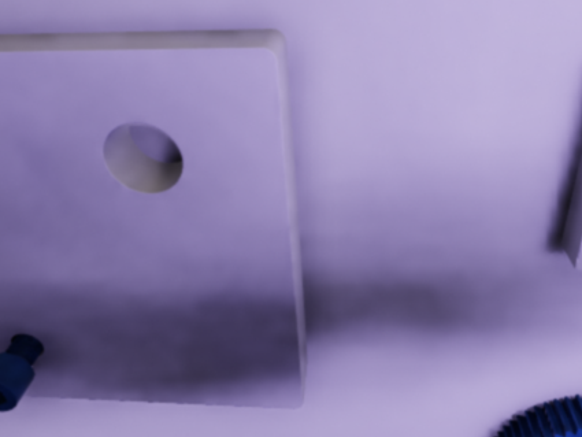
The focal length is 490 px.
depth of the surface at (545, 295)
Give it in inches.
5.2 in.
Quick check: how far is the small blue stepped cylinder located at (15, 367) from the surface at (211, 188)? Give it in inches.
2.9 in.
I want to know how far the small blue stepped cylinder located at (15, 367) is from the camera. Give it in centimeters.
13.7 cm.
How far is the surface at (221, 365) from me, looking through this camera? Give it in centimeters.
14.3 cm.
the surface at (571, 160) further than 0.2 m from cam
No.
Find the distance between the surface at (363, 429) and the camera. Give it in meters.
0.176 m.
